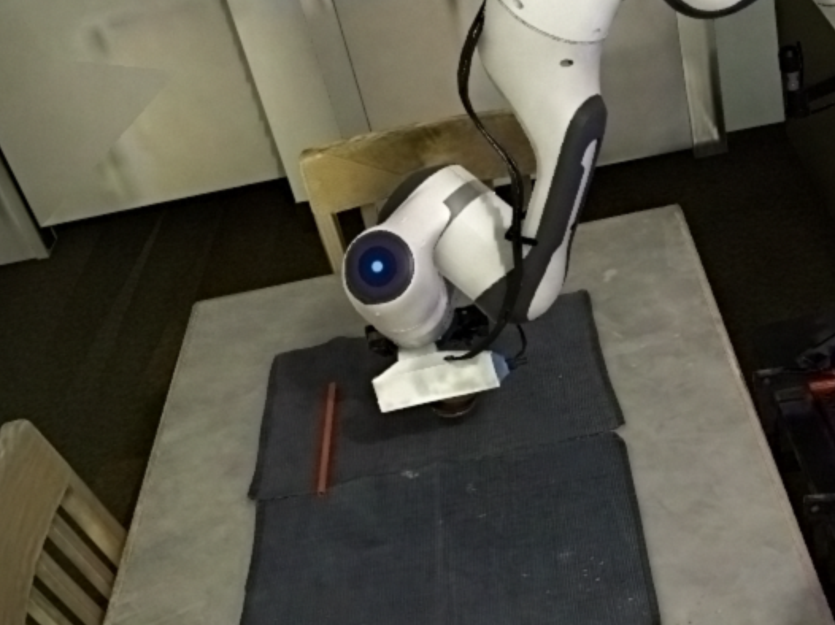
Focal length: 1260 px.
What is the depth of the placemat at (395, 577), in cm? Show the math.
Physical size ≈ 43.5 cm
Opposite edges: (243, 605), (644, 533)
Size in the image = √((644 − 243)² + (605 − 533)²) = 407 px
Depth = focal length × physical size / size in the image = 1260 × 43.5 / 407 = 134.7 cm
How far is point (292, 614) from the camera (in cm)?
132.4
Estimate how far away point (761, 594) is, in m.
1.242
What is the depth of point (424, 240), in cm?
119.6
